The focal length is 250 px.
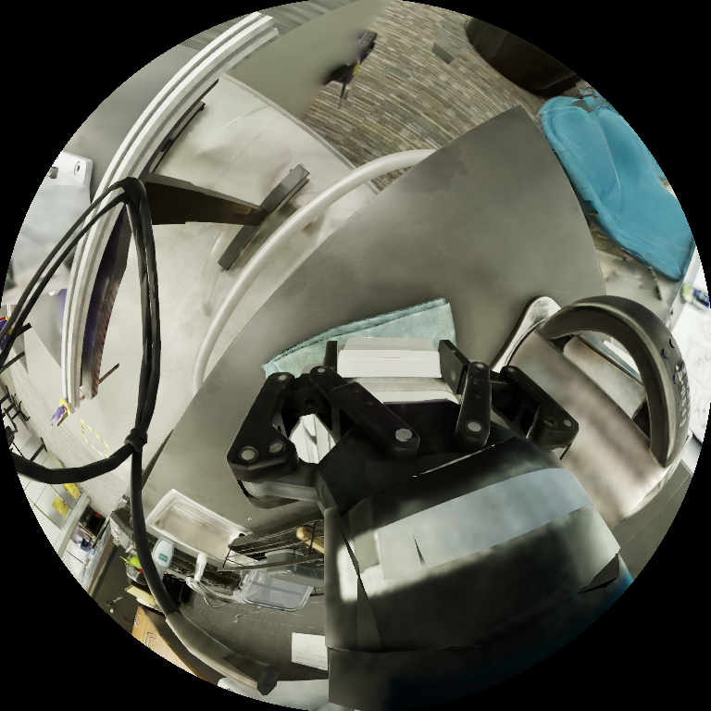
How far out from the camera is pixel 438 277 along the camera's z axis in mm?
229

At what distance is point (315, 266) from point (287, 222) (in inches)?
4.14

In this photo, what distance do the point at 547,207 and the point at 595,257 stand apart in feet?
0.411

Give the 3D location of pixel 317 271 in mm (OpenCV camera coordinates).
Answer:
(-36, -79, 222)

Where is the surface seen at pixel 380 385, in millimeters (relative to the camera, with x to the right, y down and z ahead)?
(16, 20, 164)

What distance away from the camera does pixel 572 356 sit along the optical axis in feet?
0.569

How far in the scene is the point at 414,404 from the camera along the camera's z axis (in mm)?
99

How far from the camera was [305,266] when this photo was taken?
0.219 m

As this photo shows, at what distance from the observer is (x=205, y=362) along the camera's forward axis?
13.96 inches

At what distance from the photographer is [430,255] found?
21.9cm

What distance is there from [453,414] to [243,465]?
7.9 cm

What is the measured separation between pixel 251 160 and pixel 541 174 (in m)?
1.110

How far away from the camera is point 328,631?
0.096 feet

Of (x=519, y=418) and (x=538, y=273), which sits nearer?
(x=519, y=418)

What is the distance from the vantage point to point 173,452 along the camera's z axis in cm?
33.3

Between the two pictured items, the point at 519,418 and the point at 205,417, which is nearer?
the point at 519,418

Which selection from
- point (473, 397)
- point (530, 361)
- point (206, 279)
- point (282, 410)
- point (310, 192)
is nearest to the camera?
point (473, 397)
